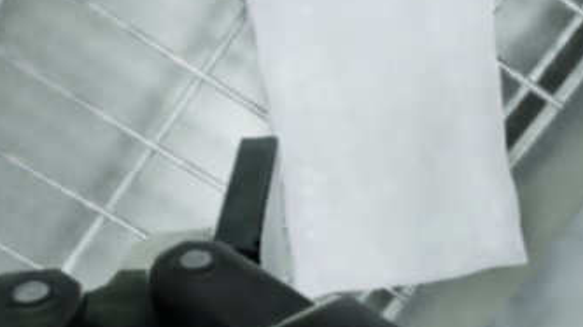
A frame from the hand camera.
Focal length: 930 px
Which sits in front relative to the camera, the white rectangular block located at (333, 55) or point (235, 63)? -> The white rectangular block located at (333, 55) is in front.
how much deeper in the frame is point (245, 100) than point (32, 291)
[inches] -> I'd say 6.7 in.
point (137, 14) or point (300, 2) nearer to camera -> Looks like point (300, 2).
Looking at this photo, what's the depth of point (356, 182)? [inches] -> It's roughly 10.5 in from the lens.
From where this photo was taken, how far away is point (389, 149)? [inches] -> About 10.4 in.
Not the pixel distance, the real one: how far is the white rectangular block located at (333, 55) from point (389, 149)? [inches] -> Close to 1.3 in.
